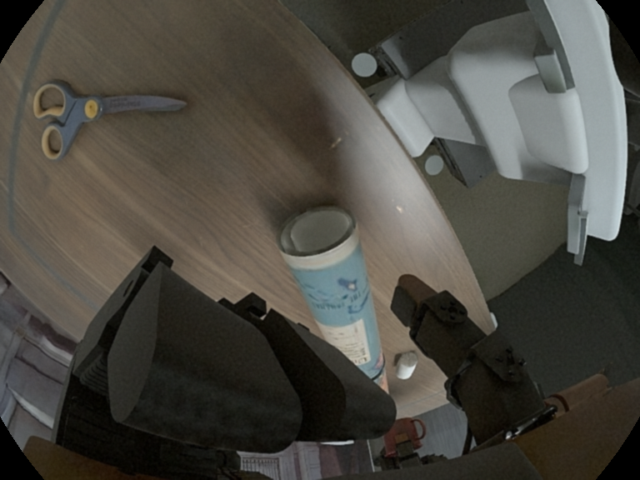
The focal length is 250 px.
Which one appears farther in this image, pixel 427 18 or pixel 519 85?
pixel 427 18

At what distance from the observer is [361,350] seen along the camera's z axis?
9.79 inches

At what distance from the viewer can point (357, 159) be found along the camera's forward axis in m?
0.19

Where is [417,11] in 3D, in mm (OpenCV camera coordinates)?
(398, -929, 666)

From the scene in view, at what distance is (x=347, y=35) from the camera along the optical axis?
74.6 cm

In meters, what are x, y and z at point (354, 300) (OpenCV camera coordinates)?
(0.028, 0.049, 0.201)

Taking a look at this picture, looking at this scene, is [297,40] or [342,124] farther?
[342,124]

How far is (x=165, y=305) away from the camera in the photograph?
0.98 inches

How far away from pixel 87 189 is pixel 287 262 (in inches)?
9.20

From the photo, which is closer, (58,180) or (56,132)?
(56,132)

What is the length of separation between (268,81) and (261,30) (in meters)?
0.04

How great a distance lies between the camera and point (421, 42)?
0.47 metres

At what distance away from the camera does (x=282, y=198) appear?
211mm

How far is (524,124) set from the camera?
0.967 feet

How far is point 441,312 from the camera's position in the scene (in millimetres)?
124

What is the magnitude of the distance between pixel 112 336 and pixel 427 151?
1.23 metres

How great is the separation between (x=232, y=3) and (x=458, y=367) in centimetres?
26.9
